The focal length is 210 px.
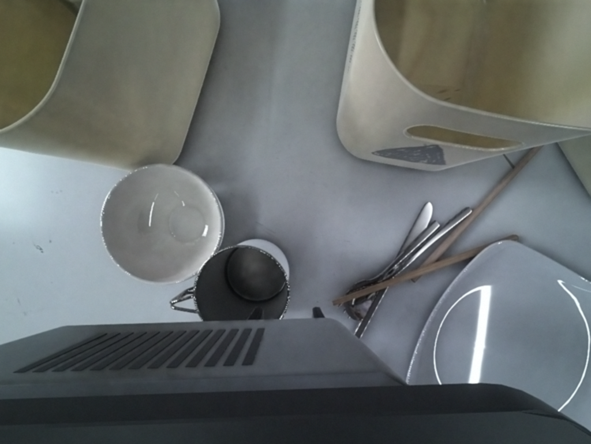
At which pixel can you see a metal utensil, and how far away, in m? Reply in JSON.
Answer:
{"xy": [356, 286], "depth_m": 0.256}

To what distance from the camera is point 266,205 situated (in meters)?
0.256

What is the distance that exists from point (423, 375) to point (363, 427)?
1.066 feet

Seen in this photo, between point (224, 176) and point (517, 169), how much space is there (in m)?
0.352

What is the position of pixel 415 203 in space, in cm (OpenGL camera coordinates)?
(14.8, 2.2, -25.8)

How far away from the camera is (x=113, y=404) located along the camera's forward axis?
19mm

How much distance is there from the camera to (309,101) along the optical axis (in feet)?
0.832

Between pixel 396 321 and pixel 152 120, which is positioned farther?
pixel 396 321

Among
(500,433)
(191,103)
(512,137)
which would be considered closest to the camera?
(500,433)

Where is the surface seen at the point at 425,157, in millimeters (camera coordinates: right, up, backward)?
(124, 62, -201)

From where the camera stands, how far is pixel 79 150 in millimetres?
149

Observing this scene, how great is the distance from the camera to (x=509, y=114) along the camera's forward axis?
0.657 ft

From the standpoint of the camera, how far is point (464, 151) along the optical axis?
0.559 ft

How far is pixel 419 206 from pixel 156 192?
30.7 cm

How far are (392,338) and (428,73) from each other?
323 millimetres

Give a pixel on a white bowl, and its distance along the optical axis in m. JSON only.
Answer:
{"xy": [183, 232], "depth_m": 0.248}

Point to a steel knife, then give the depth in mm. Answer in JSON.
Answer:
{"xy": [419, 225], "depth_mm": 255}

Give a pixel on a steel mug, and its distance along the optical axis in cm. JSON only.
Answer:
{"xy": [219, 289], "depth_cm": 23.0}

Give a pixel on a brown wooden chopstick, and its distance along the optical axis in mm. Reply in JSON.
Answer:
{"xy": [535, 150], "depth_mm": 251}

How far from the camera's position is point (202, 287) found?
0.193 m

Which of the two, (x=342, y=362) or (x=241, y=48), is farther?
(x=241, y=48)

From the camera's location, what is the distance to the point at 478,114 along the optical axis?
0.367ft
